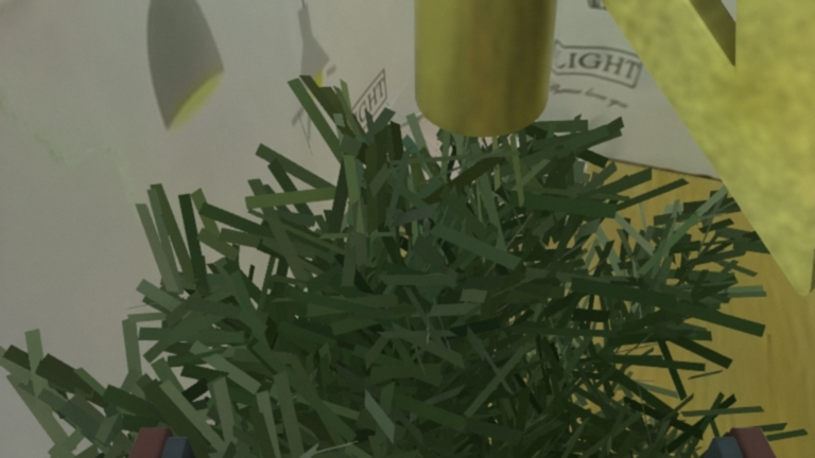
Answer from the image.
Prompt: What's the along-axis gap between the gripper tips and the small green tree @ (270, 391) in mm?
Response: 23 millimeters

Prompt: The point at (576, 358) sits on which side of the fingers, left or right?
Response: right

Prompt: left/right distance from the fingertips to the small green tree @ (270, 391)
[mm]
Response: left 38 millimeters

